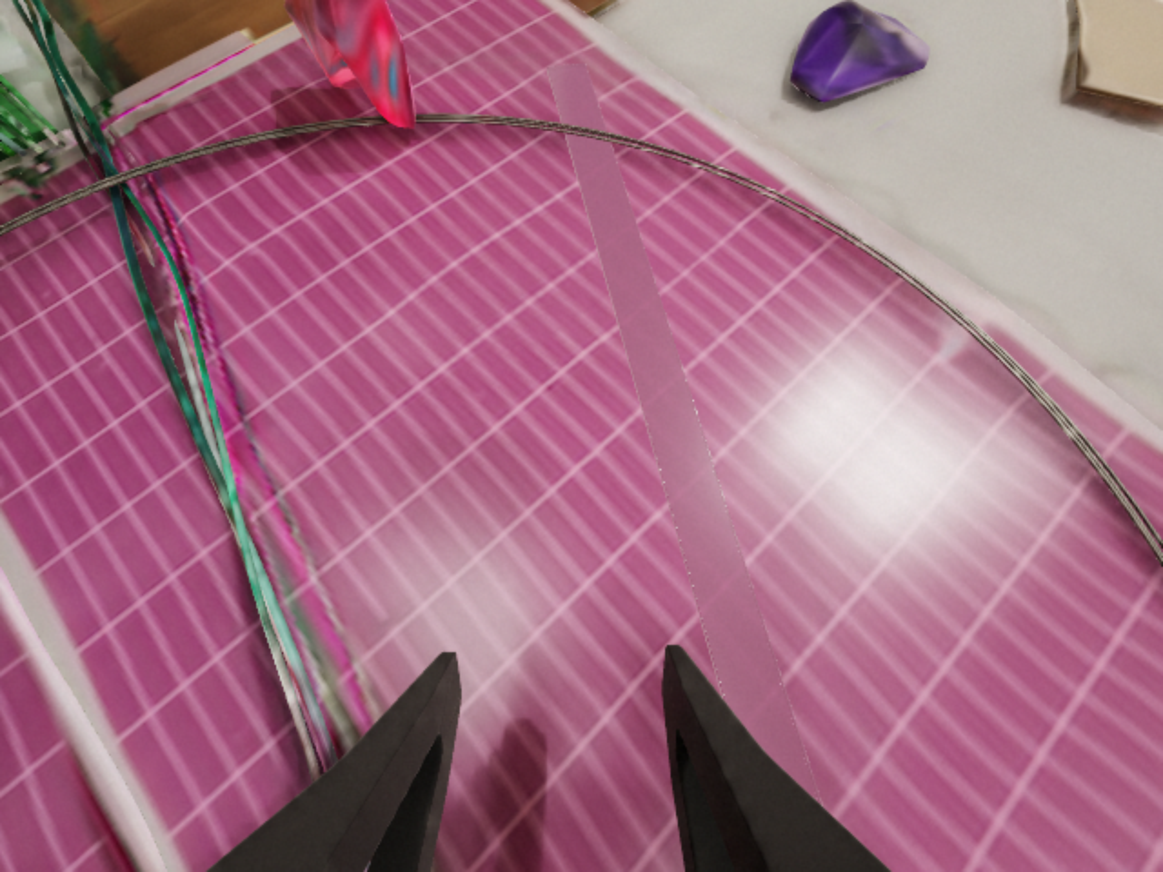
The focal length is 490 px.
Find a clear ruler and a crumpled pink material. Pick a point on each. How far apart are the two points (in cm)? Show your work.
Clear ruler: at (722, 627), depth ≈ 14.7 cm
Crumpled pink material: at (375, 49), depth ≈ 18.1 cm
Offset across the image ≈ 23.3 cm
Depth offset = 18.1 - 14.7 = 3.4 cm
Total distance = √(offset across the image² + depth offset²) = √(23.3² + 3.4²) = 23.5 cm
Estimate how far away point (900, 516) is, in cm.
16.6
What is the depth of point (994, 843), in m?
0.13
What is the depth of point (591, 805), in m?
0.14
